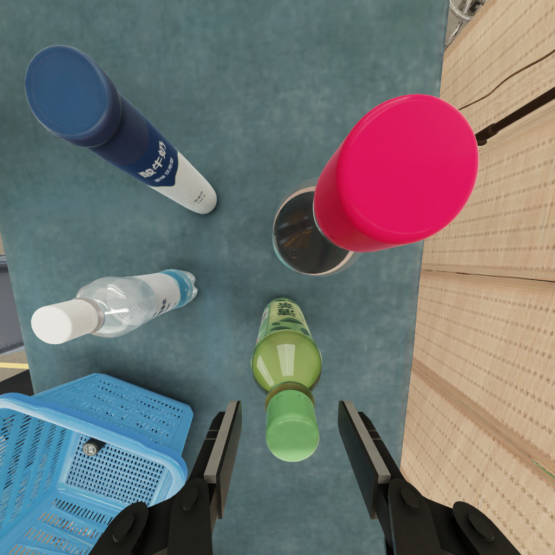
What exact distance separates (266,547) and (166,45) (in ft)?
3.10

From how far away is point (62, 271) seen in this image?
0.919 ft

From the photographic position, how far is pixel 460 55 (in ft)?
2.26

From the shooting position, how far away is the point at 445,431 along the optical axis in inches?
26.56

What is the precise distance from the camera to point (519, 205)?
0.55 m

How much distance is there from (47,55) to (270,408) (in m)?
0.24

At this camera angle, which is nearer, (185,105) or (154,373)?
(185,105)

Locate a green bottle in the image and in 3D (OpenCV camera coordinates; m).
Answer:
(281, 347), at (0.003, 0.057, 0.134)

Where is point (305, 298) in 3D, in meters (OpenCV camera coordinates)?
(0.049, 0.038, 0.286)

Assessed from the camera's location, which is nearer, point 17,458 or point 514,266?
point 17,458

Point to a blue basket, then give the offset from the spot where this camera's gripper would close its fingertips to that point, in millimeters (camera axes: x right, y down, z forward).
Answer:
(140, 439), offset (-182, 119, 104)

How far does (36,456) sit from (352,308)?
22.77 inches

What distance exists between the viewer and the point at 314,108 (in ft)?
0.82

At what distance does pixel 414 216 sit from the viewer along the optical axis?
3.4cm

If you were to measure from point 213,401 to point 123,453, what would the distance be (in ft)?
0.72

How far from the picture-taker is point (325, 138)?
255mm

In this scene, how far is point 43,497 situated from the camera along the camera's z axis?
0.31m

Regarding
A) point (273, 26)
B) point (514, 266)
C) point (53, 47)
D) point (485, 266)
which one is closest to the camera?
point (53, 47)

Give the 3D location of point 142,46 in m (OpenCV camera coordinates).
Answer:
(-0.199, -0.340, 0.239)

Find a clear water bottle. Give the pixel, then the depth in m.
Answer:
(130, 293), 0.155 m
